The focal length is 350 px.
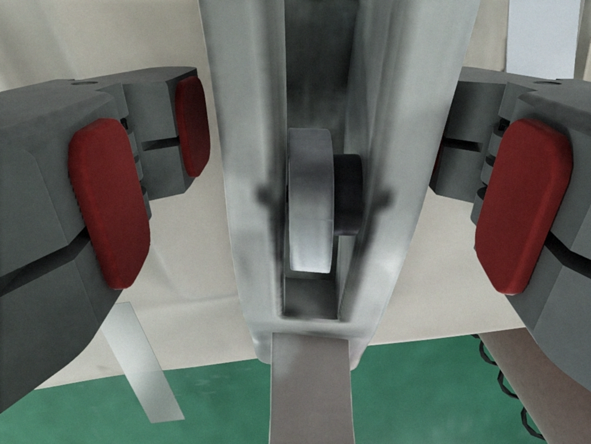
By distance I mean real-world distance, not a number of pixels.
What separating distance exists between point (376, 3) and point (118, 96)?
67mm

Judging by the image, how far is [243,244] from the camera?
0.112 m

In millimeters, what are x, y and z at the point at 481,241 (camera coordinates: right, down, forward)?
(40, 4, 76)

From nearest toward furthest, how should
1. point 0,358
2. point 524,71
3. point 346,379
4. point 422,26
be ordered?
point 0,358 < point 422,26 < point 524,71 < point 346,379

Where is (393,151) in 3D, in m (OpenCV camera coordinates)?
(0.025, -0.018, 0.088)

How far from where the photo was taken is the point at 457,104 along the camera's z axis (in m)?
0.097

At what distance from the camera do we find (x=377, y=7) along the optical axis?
8.4 centimetres

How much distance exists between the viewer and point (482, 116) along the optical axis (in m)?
0.095

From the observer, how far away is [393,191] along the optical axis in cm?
9.4

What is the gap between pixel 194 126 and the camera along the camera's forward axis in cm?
11.5

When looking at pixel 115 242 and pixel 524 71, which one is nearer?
pixel 115 242

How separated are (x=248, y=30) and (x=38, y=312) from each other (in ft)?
0.208

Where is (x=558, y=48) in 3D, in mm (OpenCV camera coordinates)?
(100, -65, 131)

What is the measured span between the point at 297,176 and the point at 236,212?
0.023m

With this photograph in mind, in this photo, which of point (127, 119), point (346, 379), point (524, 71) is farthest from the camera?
point (346, 379)

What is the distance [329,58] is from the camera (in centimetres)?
13.2

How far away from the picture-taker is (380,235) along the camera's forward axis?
0.105 metres

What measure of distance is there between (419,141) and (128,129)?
0.075 metres

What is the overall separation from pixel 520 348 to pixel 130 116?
0.413m

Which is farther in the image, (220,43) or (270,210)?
(270,210)

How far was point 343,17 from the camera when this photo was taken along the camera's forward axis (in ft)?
0.388

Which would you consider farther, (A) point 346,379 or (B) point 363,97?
(A) point 346,379
